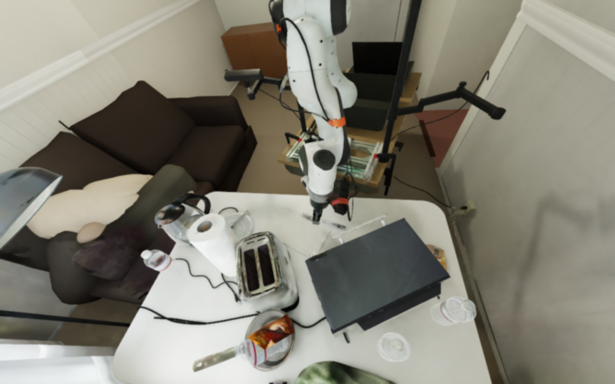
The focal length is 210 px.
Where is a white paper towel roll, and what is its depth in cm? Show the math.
Pixel: (212, 242)
Edges: (206, 257), (232, 231)
Apparent span = sqrt((232 - 206)**2 + (257 - 231)**2) = 37 px
Physical span ~ 11.9 cm
Distance from the camera = focal length * physical span / apparent span = 210 * 11.9 / 37 = 67.5 cm
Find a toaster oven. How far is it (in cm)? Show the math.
Pixel: (360, 266)
Edges: (320, 302), (429, 249)
Apparent span = sqrt((429 - 320)**2 + (302 - 249)**2) = 121 px
Physical span ~ 35.1 cm
Distance from the camera = focal length * physical span / apparent span = 210 * 35.1 / 121 = 60.9 cm
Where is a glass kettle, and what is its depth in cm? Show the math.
Pixel: (184, 213)
Edges: (171, 237), (194, 193)
Apparent span = sqrt((194 - 171)**2 + (237 - 193)**2) = 50 px
Physical span ~ 19.9 cm
Distance from the camera = focal length * physical span / apparent span = 210 * 19.9 / 50 = 83.6 cm
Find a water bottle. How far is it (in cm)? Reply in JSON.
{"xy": [157, 257], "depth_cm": 76.8}
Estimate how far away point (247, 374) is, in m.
0.657
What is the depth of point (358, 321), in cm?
53.5
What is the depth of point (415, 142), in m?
2.233
